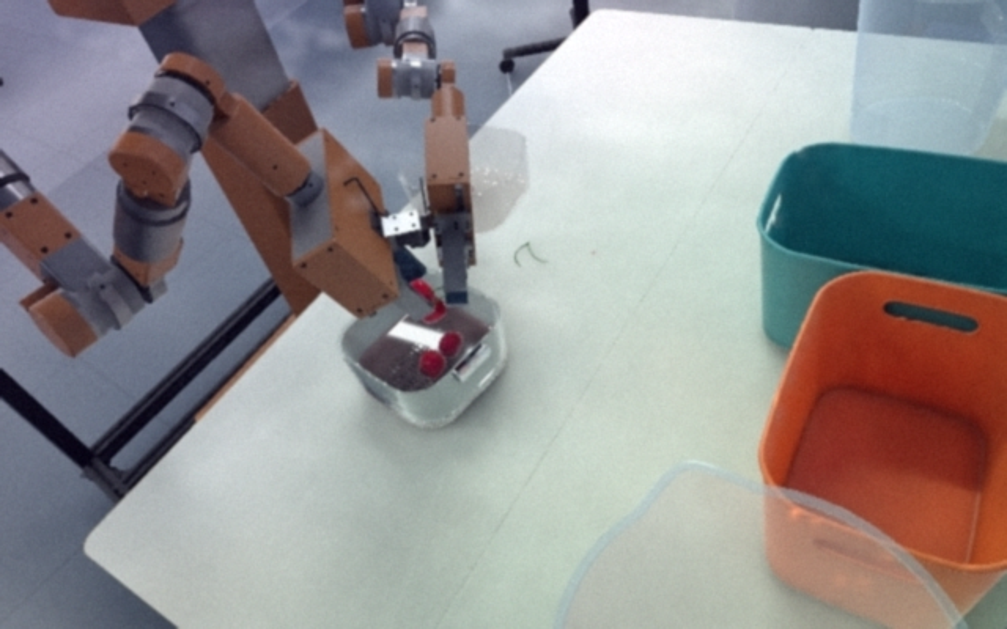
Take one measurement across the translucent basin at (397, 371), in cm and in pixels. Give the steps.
Physical size ≈ 16.2 cm
Opposite edges: (360, 382), (504, 341)
Apparent size = √((504 - 360)² + (382 - 341)²) = 150 px
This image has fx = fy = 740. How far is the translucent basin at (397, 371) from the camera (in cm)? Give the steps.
Depth = focal length × physical size / apparent size = 740 × 16.2 / 150 = 79.9 cm
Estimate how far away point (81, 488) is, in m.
1.853
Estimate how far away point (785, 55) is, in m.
1.155
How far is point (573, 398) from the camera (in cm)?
79.1
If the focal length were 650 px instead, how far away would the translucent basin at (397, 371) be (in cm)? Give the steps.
Depth = focal length × physical size / apparent size = 650 × 16.2 / 150 = 70.2 cm
